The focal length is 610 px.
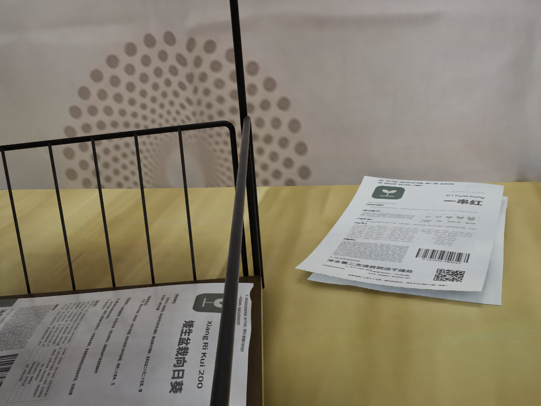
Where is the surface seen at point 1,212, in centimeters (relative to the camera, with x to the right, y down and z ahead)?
(-25.2, 0.9, 56.9)

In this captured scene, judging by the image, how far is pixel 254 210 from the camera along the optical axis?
36.3 cm

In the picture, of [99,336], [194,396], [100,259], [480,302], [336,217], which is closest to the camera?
[194,396]

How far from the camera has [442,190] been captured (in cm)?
48.9

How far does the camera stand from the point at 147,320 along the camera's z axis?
12.81 inches

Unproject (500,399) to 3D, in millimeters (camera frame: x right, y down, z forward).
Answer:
(104, 89, 277)

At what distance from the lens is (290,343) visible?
0.332 m

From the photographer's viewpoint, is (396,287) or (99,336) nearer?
(99,336)

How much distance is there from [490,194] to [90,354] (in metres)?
0.322

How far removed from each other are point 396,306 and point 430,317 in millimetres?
22

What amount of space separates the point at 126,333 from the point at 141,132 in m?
0.112

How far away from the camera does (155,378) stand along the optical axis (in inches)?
11.09

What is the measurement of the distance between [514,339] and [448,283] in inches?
2.14

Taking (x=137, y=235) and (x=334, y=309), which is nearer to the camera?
(x=334, y=309)

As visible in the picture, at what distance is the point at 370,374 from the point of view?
30.2 centimetres

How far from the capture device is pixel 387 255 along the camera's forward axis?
1.329ft

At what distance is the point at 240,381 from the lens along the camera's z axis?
0.911 ft
